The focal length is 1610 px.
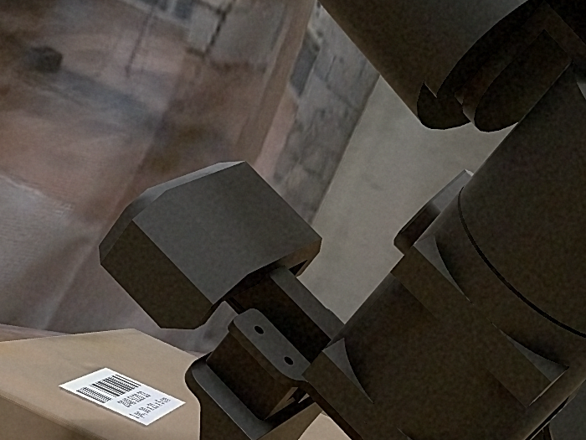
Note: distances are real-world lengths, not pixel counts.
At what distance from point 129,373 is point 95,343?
0.129ft

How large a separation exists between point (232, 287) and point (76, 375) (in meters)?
0.169

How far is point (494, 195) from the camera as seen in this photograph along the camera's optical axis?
400 millimetres

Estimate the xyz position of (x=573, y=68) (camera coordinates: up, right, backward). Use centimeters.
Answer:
(3.6, 6.7, -39.3)

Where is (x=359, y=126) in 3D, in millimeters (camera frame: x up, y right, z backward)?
(91, 65, -1597)

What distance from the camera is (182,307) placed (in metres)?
0.443

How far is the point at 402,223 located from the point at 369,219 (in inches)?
1.38

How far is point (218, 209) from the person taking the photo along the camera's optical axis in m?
0.456

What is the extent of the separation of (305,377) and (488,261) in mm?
63

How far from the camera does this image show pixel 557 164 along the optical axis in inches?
15.19

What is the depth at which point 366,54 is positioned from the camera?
432mm

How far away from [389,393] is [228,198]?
80mm

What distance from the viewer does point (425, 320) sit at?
16.19 inches

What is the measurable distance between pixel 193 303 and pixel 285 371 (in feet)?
0.103

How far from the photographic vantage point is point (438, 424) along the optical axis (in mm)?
417

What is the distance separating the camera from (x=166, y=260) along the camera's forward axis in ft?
1.449

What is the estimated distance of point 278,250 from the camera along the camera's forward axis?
1.505 feet

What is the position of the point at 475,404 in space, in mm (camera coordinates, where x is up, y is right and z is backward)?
(-47, 46, -412)
